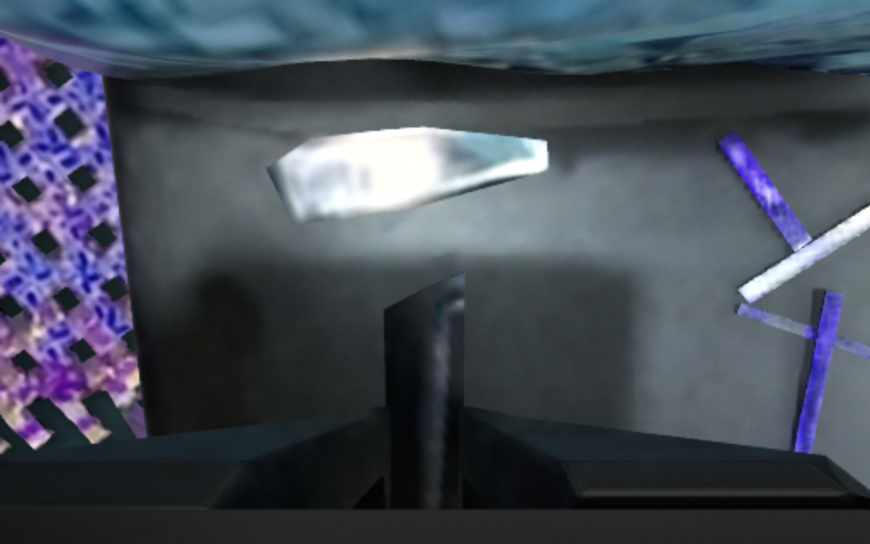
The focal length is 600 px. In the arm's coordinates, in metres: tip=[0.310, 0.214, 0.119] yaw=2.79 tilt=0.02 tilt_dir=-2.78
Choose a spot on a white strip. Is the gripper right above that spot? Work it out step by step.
White strip: pixel (773, 277)
Going straight down, the gripper lands at: (424, 376)
Gap right in the image ≈ 0.081 m
Gap up in the image ≈ 0.024 m
Image right, in the arm's axes = (cos(yaw), sin(yaw)) = (cos(2.79), sin(2.79)) = (-0.939, 0.344)
Image up, in the arm's axes = (-sin(yaw), cos(yaw)) = (-0.344, -0.939)
Move = gap right × image right + gap up × image up = 0.081 × (-0.939, 0.344) + 0.024 × (-0.344, -0.939) = (-0.084, 0.005) m
Target = tip + move = (0.310, 0.214) + (-0.084, 0.005) = (0.226, 0.219) m
Length of the move = √((-0.084)² + 0.005²) = 0.084 m
Lined up (within 0.02 m)? 0.084 ≥ 0.02, so no
